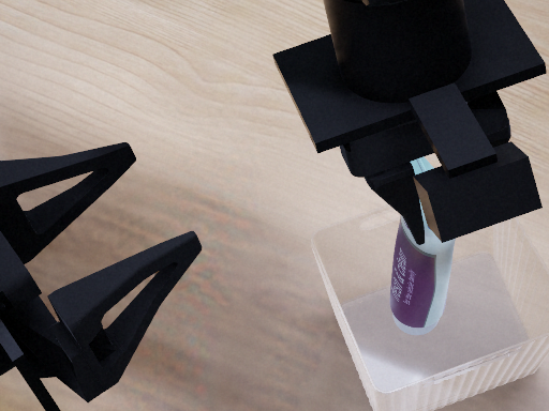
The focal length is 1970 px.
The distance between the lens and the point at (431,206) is 764 millimetres.
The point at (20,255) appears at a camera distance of 956 millimetres.
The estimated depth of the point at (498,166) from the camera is 765 millimetres.
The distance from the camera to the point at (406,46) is 801 millimetres.
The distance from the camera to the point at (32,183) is 920 millimetres.
